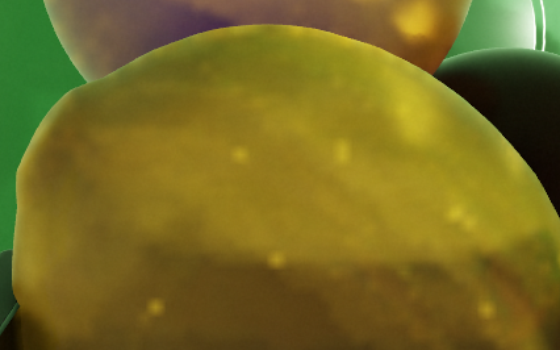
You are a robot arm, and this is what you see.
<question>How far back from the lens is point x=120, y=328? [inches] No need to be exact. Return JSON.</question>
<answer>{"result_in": 4}</answer>
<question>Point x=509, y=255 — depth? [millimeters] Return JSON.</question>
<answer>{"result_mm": 103}</answer>
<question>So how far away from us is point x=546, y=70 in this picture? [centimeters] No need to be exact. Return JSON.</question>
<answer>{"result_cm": 17}</answer>
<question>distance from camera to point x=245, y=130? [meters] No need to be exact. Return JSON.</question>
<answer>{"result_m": 0.10}</answer>
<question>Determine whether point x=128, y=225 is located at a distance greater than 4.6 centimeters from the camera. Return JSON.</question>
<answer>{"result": true}</answer>
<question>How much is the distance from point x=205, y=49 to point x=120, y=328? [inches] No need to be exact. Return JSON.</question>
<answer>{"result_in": 1}</answer>
